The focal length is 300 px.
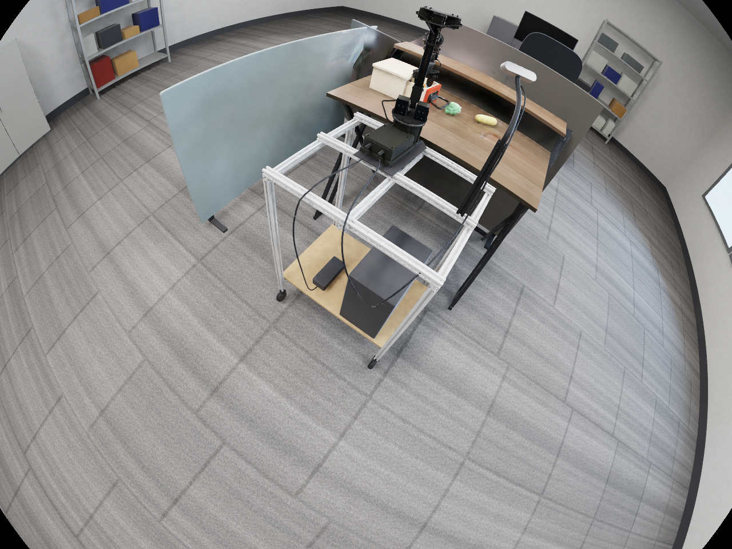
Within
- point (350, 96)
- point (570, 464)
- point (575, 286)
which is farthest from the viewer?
point (575, 286)

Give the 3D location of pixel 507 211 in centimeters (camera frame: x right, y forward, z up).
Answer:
(77.9, 149.7, 34.8)

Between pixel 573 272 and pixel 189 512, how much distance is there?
8.157ft

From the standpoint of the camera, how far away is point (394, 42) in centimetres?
126.7

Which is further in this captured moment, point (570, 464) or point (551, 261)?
point (551, 261)

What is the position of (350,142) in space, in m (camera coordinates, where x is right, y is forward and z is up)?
(-0.051, 0.941, 0.446)

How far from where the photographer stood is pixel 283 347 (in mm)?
1169

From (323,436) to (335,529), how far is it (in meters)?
0.39

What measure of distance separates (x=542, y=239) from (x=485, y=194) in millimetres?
1316

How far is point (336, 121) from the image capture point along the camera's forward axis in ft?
6.04

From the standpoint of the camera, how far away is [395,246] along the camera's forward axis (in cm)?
61.7

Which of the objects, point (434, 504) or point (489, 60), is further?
point (489, 60)

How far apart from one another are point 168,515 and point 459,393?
1.34 m

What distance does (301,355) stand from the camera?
1167mm

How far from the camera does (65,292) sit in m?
1.03

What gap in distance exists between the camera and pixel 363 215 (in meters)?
1.60

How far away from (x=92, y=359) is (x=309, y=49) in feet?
5.93

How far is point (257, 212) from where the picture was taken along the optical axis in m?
1.49

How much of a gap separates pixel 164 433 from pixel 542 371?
5.798ft

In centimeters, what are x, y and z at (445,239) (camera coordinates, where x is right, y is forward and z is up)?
(44.3, 161.4, 19.2)

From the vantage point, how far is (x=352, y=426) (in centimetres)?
105.8

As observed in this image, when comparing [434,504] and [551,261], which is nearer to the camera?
[434,504]

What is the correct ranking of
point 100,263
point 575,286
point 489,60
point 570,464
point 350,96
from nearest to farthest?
1. point 350,96
2. point 489,60
3. point 570,464
4. point 100,263
5. point 575,286
